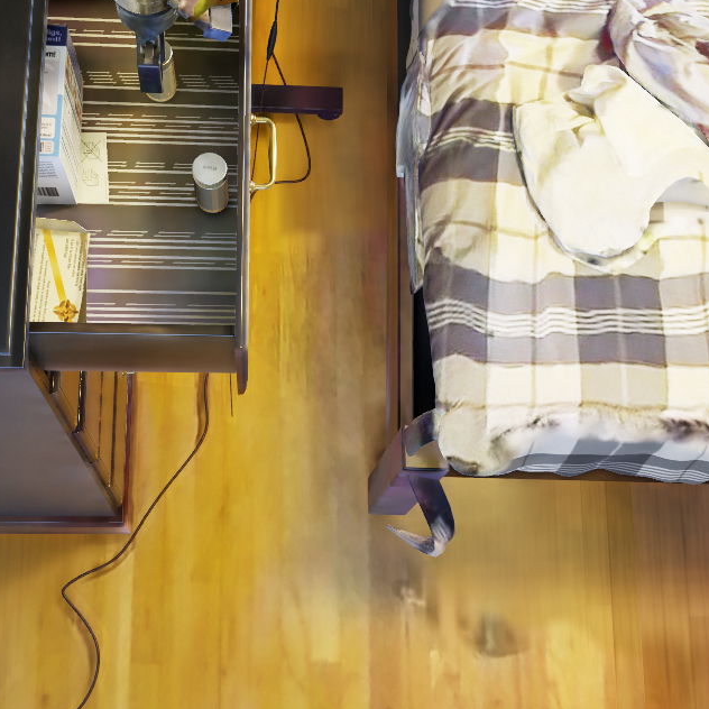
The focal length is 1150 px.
Question: Estimate the distance that separates the printed cardboard near <90, 193> and the crumpled cloth near <634, 140>. Roughly is fine.
Answer: 1.0 metres

Question: How far is the printed cardboard near <90, 193> from me, looking through this camera? Roughly is fine.
Answer: 1.6 metres

Question: Are the camera and the spot at <366, 286> separated by more than 6 metres? Reply YES or NO.
Answer: NO

Question: Give me the range from the camera to the spot at <476, 708>. Roughly is fine.
Answer: 2.3 metres

Question: For this image, determine the depth of the crumpled cloth near <634, 140>. Roughly is fine.
Answer: 2.0 metres

Question: the depth at the spot at <15, 385>? Roughly is fine.
Answer: 1.4 metres

Question: What is the depth value of the spot at <425, 459>? Roughly is fine.
Answer: 2.0 metres

